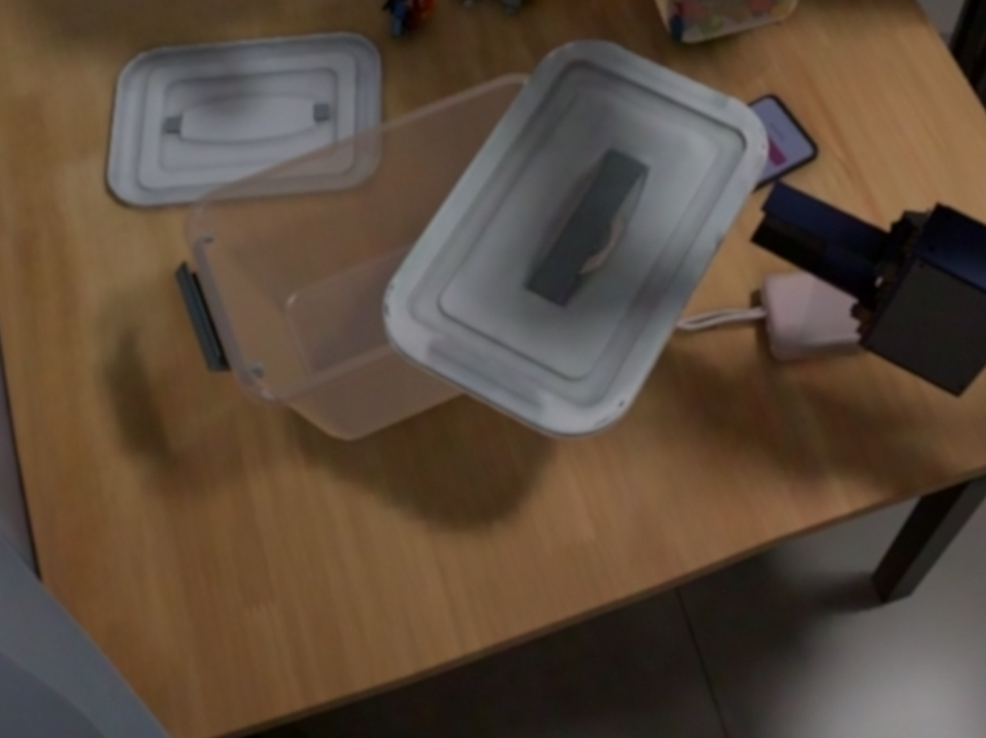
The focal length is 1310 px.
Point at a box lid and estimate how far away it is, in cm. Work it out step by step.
Location: (678, 188)
Edge pixels: (466, 170), (691, 297)
Span in pixels = √((691 - 466)² + (297 - 170)²) = 258 px
Actual span ≈ 19.6 cm
Distance = focal length · actual span / span in pixels = 1310 · 19.6 / 258 = 99.5 cm
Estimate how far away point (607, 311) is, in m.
0.939
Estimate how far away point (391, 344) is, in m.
0.936
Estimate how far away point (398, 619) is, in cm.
100.6
